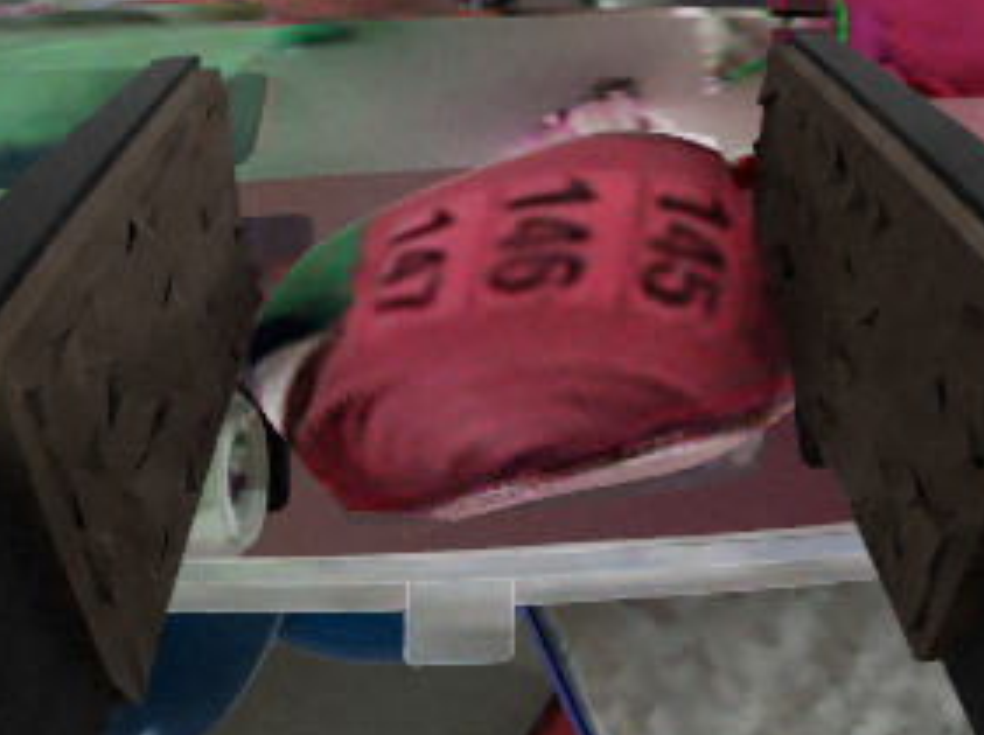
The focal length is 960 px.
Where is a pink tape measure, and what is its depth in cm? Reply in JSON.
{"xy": [530, 383], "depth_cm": 7.1}
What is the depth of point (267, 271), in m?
0.106
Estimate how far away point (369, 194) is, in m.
0.116
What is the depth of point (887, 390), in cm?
5.6
